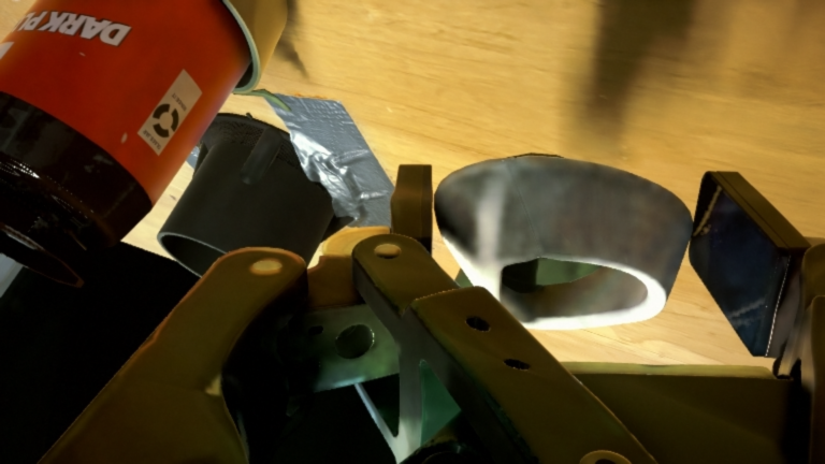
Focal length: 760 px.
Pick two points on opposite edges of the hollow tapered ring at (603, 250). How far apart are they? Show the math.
Real span: about 4.8 cm
Opposite edges: (443, 241), (689, 241)
Span in pixels = 689 - 443 = 246 px
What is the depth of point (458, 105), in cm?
31.0
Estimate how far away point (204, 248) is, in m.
0.450
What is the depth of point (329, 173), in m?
0.404
